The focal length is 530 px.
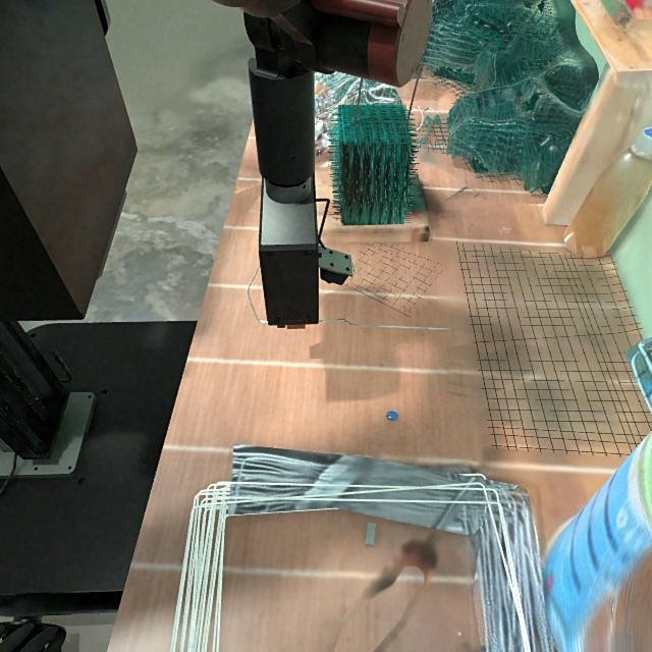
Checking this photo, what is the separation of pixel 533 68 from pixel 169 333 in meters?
0.873

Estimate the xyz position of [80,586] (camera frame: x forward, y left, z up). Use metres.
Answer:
(0.848, 0.393, -0.418)

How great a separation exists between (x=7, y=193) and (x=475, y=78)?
0.817 m

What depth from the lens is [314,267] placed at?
1.298 feet

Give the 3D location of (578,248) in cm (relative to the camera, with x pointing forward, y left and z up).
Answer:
(70.9, -33.8, 10.5)

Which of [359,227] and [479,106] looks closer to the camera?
[359,227]

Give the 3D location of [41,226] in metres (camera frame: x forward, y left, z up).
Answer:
(0.440, 0.237, 0.083)

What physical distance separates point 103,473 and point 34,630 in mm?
331

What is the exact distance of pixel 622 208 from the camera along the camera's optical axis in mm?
645

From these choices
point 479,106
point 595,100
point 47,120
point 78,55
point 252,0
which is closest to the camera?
point 252,0

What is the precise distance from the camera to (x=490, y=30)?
923 millimetres

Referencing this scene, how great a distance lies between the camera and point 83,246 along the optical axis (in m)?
0.521

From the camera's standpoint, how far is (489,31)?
923 millimetres

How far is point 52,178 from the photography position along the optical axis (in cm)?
46.1

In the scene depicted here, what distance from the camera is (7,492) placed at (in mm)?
940

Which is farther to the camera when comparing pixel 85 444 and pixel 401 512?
pixel 85 444

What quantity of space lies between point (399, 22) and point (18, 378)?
0.828m

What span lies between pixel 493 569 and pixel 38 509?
0.801 meters

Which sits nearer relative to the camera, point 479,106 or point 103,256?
point 103,256

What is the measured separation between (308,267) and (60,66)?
310 millimetres

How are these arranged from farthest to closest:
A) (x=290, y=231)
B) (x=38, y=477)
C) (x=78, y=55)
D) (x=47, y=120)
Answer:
(x=38, y=477)
(x=78, y=55)
(x=47, y=120)
(x=290, y=231)

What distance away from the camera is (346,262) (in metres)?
0.493

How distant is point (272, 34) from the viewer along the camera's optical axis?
1.016ft
